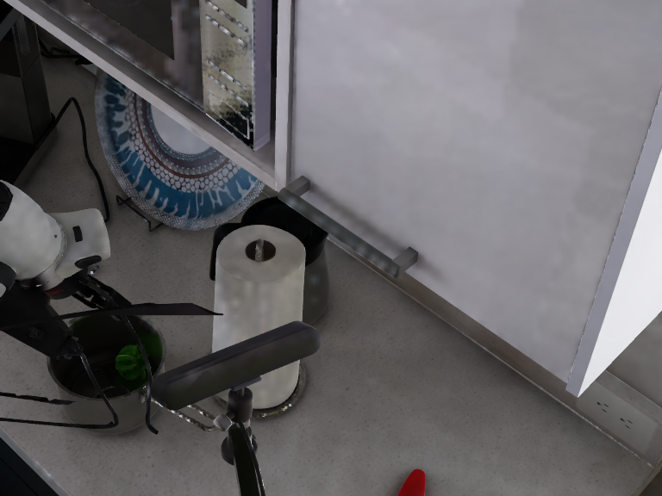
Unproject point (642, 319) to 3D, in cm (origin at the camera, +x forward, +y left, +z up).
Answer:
(118.5, -32.4, -7.4)

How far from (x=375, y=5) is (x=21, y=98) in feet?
3.573

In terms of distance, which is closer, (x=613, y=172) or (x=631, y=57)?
(x=631, y=57)

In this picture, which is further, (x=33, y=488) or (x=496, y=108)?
(x=33, y=488)

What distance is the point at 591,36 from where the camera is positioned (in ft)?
2.960

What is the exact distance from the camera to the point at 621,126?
3.049ft

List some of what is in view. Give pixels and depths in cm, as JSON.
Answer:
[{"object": "black power cord", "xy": [107, 208], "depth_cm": 199.6}]

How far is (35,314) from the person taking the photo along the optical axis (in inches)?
54.04

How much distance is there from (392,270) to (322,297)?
0.623 metres

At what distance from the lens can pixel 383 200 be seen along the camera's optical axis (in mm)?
1212

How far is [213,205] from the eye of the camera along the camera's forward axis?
1.926 meters

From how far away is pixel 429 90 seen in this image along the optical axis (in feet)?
3.508

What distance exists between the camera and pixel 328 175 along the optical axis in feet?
4.127

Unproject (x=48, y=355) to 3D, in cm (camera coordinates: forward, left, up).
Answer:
(136.5, 33.8, -12.9)

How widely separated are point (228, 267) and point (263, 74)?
13.72 inches

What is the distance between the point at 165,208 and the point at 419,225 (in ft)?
2.893

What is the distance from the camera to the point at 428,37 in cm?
103.2

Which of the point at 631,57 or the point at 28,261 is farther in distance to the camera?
the point at 28,261
